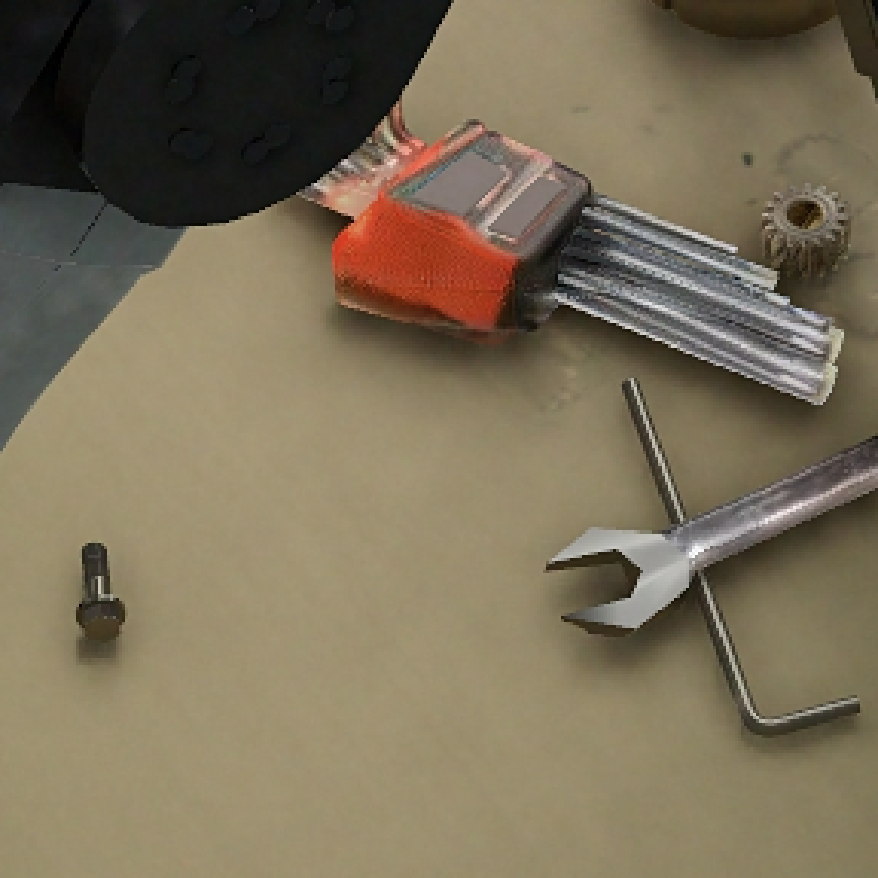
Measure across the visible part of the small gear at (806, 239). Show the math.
Actual size ≈ 2.3 cm
Edge pixels: (806, 182), (806, 279)
Size in the image = 279 - 182 = 97 px
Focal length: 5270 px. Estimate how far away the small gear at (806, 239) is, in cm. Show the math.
Depth = focal length × actual size / size in the image = 5270 × 2.3 / 97 = 125.0 cm
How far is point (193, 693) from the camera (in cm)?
117.3
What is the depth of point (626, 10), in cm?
128.9
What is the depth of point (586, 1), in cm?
129.2
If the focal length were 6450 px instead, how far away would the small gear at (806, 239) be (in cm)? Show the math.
Depth = focal length × actual size / size in the image = 6450 × 2.3 / 97 = 152.9 cm
